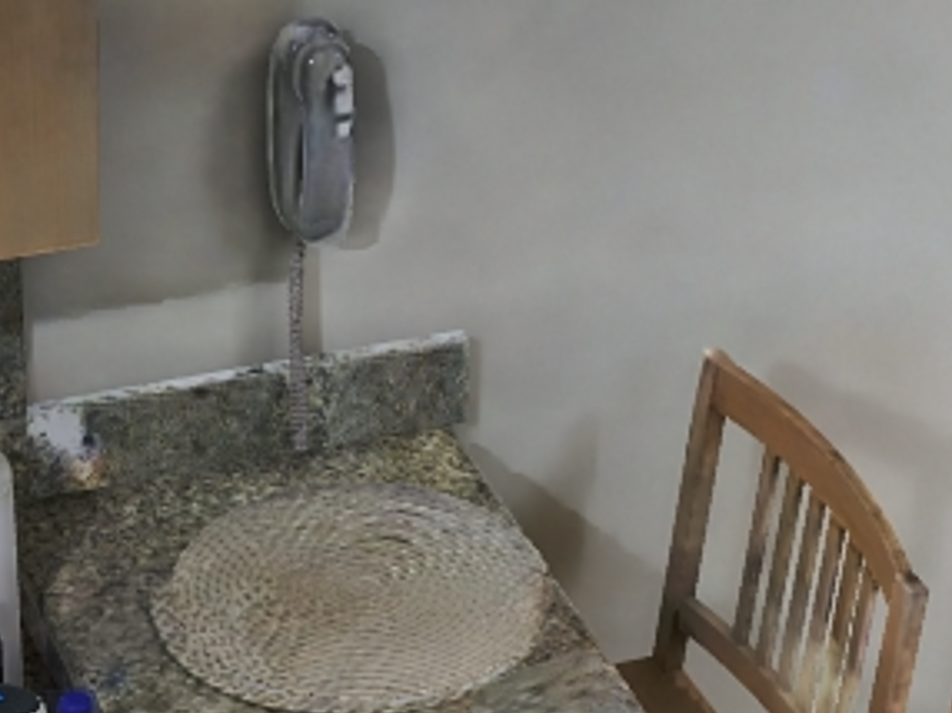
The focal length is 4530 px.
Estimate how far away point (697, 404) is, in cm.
472.7
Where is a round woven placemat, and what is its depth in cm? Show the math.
Position in the image: (341, 594)
Opposite edges: (173, 589), (551, 589)
Size in the image = 551 - 173 = 378 px
True size ≈ 36.8 cm
Distance = focal length × true size / size in the image = 4530 × 36.8 / 378 = 441.0 cm
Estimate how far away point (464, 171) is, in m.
4.561
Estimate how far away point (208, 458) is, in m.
4.592
